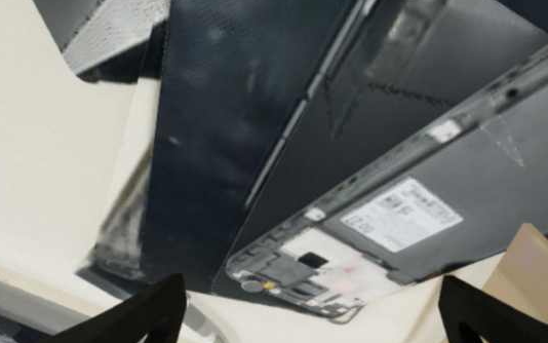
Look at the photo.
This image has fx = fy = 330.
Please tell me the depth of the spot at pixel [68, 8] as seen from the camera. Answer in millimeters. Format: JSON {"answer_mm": 96}
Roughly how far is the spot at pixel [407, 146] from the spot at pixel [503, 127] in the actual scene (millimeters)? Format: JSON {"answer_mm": 25}
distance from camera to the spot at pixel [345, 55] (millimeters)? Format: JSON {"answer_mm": 77}
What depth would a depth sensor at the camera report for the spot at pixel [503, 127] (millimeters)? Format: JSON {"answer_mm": 82}
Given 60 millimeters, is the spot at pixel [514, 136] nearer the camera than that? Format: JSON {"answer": false}
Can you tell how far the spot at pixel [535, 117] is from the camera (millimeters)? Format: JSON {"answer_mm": 79}
